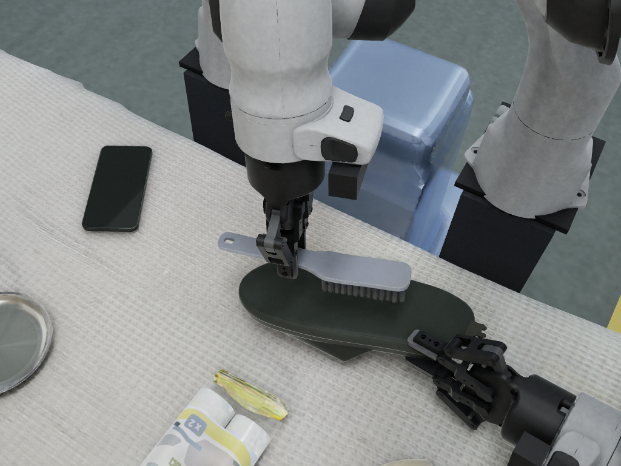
Guess how far the black smartphone located at (x=111, y=187) is from the lens.
a. 89.6 cm b. 148.4 cm
a.
Camera distance of the grey brush located at (x=334, y=275)?
a. 33.3 cm b. 135.6 cm c. 67.2 cm d. 16.5 cm
c.
Point (x=470, y=358) is how far from the camera?
a. 63.8 cm b. 19.9 cm c. 29.3 cm d. 43.2 cm
a.
For point (x=278, y=373) and point (x=422, y=184), whose distance to the camera is larger?
a. point (x=278, y=373) b. point (x=422, y=184)
b.
How distant is the grey brush located at (x=334, y=275) from the black smartphone located at (x=111, y=187)?
a. 4.0 cm b. 39.4 cm c. 18.4 cm d. 8.5 cm
b.
which of point (x=437, y=452) and point (x=46, y=153) does the camera see from farther away
a. point (x=46, y=153) b. point (x=437, y=452)
a.
I want to know how far point (x=26, y=434) is from the camera.
a. 49.1 cm b. 140.3 cm c. 98.9 cm d. 69.7 cm
d.
depth from camera for point (x=307, y=449)
a. 69.9 cm b. 32.4 cm
a.
